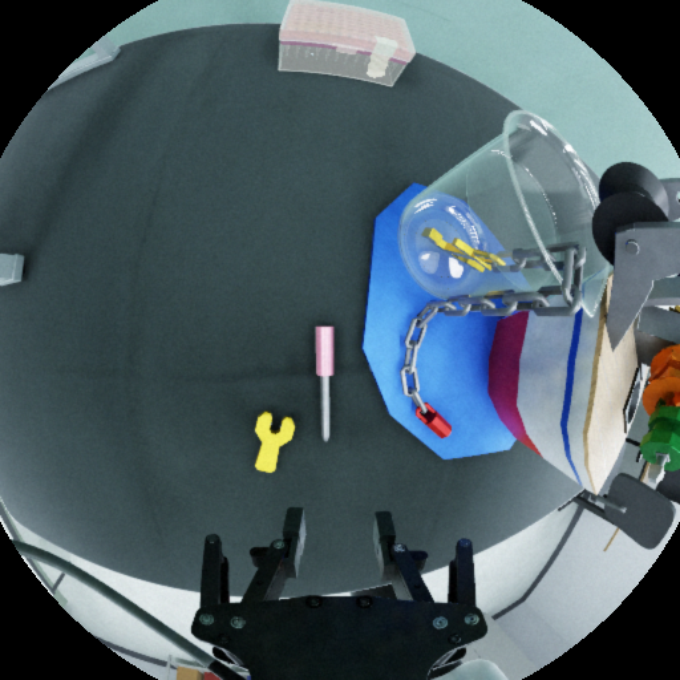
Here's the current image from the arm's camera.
By how much does the camera's distance to the pink pipette tip box near <348, 47> exceed its distance to the surface at <388, 549>?
Answer: Approximately 3.2 cm
By how much does the camera's distance to the pink-handled grey rod near <324, 373> exceed its distance to the surface at <616, 221>?
Answer: Approximately 11.7 cm
Can you estimate how far the pink-handled grey rod near <324, 373> is from the pink pipette tip box near <348, 47>?
Answer: Approximately 26.5 cm
Distance of the chain near <433, 424> from the lens?
Answer: Approximately 18.3 cm
Which is closer to where the photo was taken from, the surface at <56, 429> or the surface at <432, 67>?
Answer: The surface at <56, 429>
Say the depth of the surface at <344, 457>.
Answer: Approximately 19.0 cm
